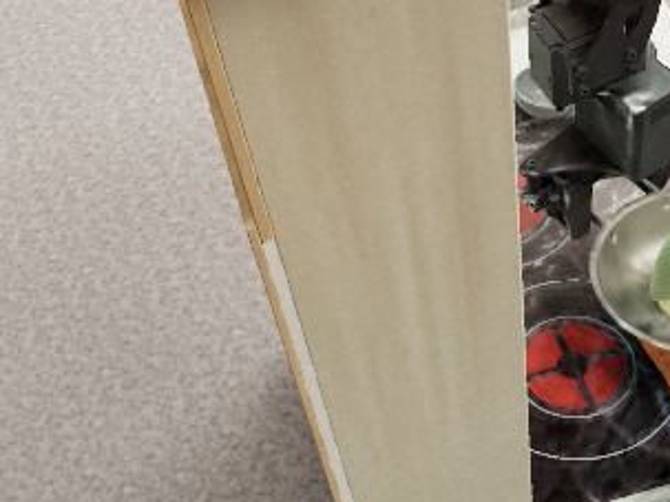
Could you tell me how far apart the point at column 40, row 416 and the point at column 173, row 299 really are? Around 0.2 m, point to point.
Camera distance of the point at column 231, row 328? Estimated at 1.5 m.
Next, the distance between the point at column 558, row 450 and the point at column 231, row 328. Looks like 0.9 m.
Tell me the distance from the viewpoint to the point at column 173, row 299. Looks like 1.5 m.
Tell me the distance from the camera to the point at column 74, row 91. It's 1.8 m away.
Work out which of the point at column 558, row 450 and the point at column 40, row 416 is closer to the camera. The point at column 558, row 450 is closer.
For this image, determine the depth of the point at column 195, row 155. Depth: 1.7 m.
